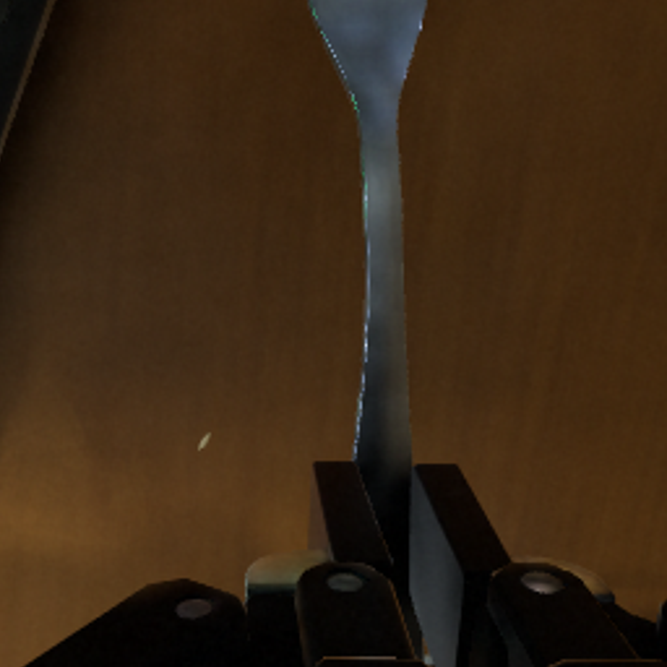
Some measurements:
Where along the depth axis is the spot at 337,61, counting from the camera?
about 17.4 centimeters
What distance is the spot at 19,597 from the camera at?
about 30.2 centimeters
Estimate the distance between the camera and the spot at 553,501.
about 30.5 centimeters
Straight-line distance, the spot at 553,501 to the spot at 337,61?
about 17.1 centimeters
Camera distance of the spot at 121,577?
about 30.3 centimeters
